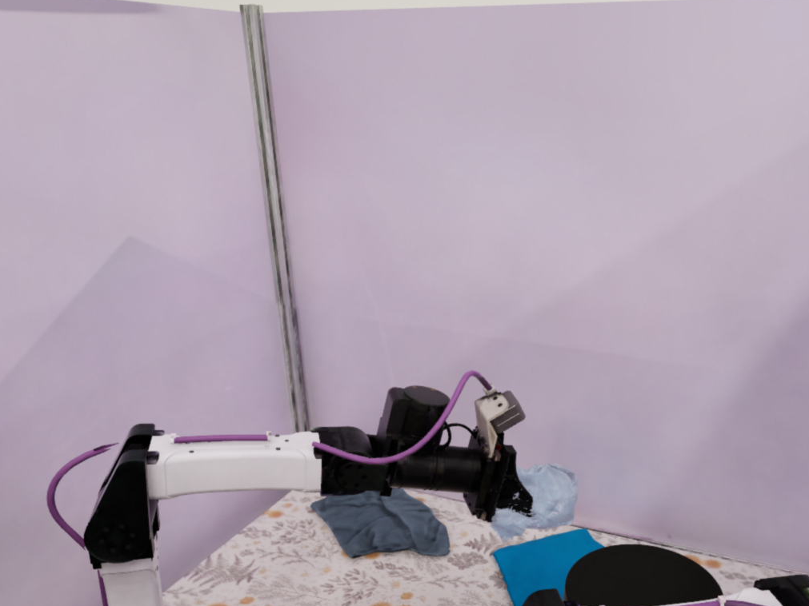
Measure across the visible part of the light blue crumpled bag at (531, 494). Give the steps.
Actual size ≈ 7.7 cm
Endpoints: (528, 468), (536, 529)
Size in the image = √((536 - 528)² + (529 - 468)²) = 62 px
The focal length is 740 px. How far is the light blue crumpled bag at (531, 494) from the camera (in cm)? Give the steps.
Distance from the camera = focal length · actual size / size in the image = 740 · 7.7 / 62 = 91.9 cm
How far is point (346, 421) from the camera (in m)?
1.651
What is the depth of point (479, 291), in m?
1.410
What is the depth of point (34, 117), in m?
1.012
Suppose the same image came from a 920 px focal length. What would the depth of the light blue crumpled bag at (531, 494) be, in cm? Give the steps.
Distance from the camera = focal length · actual size / size in the image = 920 · 7.7 / 62 = 114.3 cm
